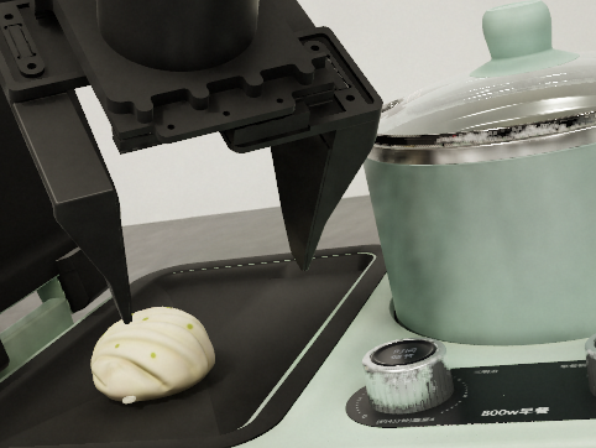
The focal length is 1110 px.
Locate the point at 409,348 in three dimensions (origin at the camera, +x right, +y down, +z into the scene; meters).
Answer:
(0.043, 0.048, 0.428)

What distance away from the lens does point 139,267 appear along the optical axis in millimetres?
937

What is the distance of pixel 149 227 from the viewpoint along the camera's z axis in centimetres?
108.3

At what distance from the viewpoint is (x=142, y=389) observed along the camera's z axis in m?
0.49

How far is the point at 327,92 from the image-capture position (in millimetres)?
396

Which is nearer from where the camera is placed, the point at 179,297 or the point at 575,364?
the point at 575,364

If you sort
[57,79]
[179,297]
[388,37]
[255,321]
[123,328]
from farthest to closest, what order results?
1. [388,37]
2. [179,297]
3. [255,321]
4. [123,328]
5. [57,79]

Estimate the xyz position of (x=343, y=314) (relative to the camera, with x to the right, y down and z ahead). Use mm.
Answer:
(22, 44, 537)

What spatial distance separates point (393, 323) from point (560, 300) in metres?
0.09

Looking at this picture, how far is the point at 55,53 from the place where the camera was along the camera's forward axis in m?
0.41

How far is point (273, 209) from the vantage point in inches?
41.21

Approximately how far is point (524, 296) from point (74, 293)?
272 millimetres

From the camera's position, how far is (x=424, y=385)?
41.0 cm

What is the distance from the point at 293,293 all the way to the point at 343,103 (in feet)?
0.75

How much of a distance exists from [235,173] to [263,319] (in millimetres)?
503

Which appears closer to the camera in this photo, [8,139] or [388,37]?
[8,139]

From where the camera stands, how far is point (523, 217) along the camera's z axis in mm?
442
